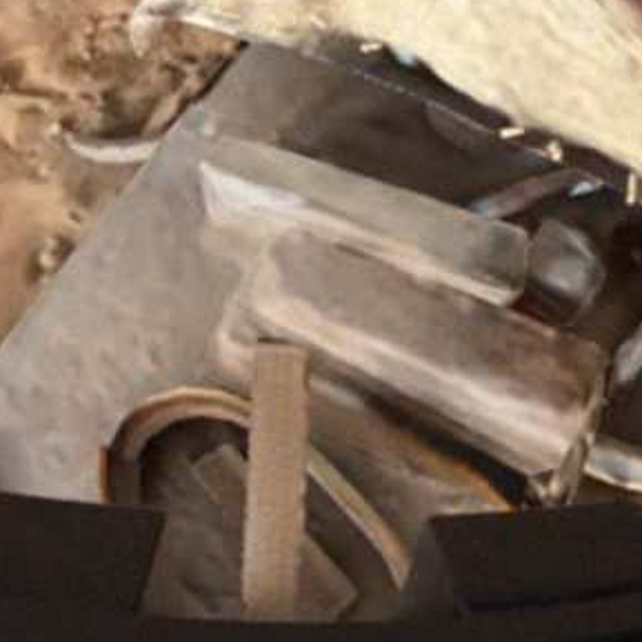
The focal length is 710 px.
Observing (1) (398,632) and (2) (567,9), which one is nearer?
(1) (398,632)

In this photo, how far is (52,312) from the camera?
24.3 cm

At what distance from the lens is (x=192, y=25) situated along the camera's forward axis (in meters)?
0.396

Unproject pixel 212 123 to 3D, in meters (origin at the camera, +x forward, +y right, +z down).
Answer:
(0.281, -0.045, -0.081)

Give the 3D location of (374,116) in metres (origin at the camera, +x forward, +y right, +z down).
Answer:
(0.281, 0.023, -0.084)

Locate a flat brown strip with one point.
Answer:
[287,374]

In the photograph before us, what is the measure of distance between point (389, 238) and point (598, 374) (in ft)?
0.255

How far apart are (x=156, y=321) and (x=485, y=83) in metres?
0.136

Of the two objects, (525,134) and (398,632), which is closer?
(398,632)

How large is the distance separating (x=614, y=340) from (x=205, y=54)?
11.13 inches

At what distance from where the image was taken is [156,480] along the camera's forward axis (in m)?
0.219

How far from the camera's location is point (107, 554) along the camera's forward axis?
4.5 centimetres

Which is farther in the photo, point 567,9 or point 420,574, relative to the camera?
point 567,9

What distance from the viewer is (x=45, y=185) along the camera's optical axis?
0.348 meters

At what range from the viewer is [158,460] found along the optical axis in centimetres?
22.2

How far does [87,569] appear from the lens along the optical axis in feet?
0.143

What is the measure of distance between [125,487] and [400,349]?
92mm

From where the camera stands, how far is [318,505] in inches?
8.59

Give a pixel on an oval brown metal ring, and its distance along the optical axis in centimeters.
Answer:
(112,489), 19.1 centimeters
